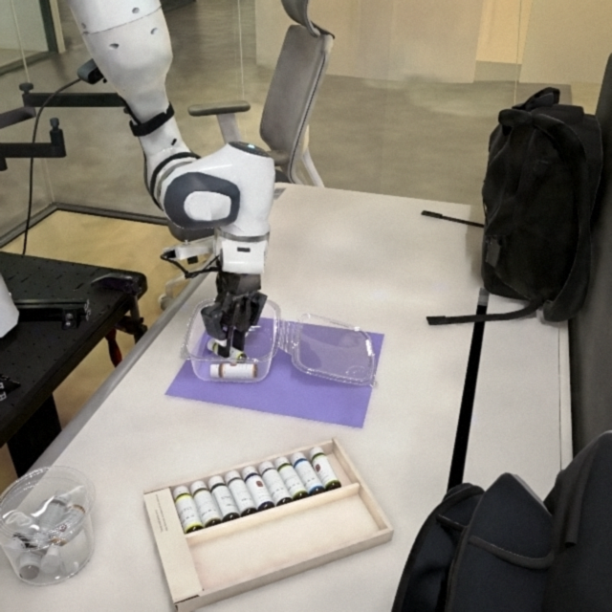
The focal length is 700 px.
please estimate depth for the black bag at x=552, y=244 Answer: 127.0 cm
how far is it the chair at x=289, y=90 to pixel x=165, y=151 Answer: 152.6 cm
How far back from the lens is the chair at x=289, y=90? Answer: 250.9 cm
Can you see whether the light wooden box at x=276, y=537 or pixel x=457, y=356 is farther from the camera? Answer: pixel x=457, y=356
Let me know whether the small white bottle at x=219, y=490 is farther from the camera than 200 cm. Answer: no
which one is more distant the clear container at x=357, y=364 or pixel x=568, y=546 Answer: the clear container at x=357, y=364
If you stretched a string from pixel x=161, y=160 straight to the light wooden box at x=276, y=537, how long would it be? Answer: 58.5 cm
